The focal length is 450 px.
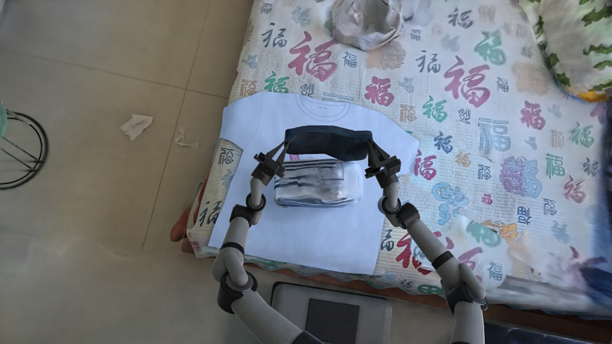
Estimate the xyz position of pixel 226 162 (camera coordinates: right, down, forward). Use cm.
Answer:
(-28.3, -3.5, 161.0)

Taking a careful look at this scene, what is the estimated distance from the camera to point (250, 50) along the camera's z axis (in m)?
1.742

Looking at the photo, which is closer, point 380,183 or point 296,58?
point 380,183

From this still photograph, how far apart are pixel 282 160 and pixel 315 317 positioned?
29.02 inches

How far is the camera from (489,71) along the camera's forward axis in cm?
179.2

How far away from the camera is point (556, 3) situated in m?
1.815

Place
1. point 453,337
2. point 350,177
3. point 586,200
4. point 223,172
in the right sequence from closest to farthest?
point 453,337 → point 350,177 → point 223,172 → point 586,200

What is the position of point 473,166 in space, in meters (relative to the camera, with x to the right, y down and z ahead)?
(0.629, -0.019, 1.688)

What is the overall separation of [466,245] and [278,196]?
71.0 centimetres

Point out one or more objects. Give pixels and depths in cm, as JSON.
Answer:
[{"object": "striped cloth", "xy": [301, 184], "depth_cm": 146.7}, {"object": "stool", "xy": [2, 120], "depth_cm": 153.1}, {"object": "black rectangular slab", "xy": [308, 135], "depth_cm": 133.5}]

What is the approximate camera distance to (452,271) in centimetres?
121.7

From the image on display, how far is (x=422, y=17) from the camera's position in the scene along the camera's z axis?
71.81 inches

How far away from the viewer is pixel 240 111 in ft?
5.441

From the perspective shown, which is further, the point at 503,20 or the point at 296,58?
the point at 503,20

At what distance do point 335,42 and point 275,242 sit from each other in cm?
80.7

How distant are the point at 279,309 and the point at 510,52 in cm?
137.9

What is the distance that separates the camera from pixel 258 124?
164.9 cm

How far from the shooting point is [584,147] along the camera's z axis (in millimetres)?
1759
